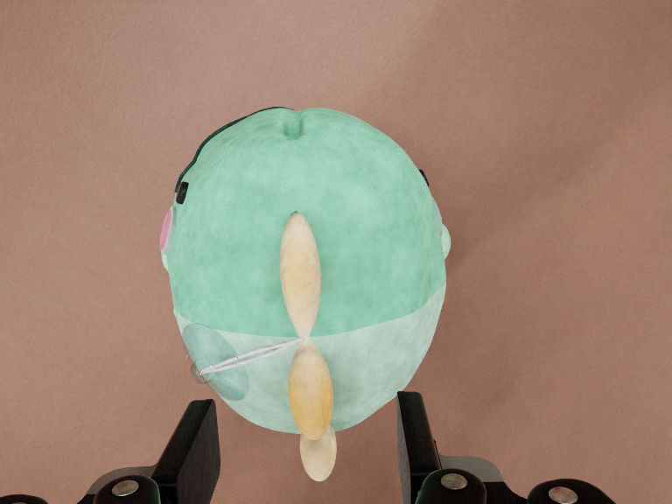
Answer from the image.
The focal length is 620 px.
What's the camera's distance to the green dinosaur plush at <281, 244>? (Unit: centimeters) Format: JSON
Answer:
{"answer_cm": 18.5}
Depth estimate for pixel <126, 337>, please. (Unit: centimeters) Format: JSON
Answer:
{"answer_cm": 38.8}
Can you estimate how far the green dinosaur plush at <281, 244> is from pixel <363, 266>? (Unit: centimeters) Format: JSON
Answer:
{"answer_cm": 2.6}
How much distance separates the camera from pixel <10, 375>? (Unit: centimeters) Format: JSON
Answer:
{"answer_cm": 39.5}
What's the distance between pixel <10, 375> and pixel <126, 337>? (Unit: centimeters) Format: JSON
Answer:
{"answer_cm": 8.1}
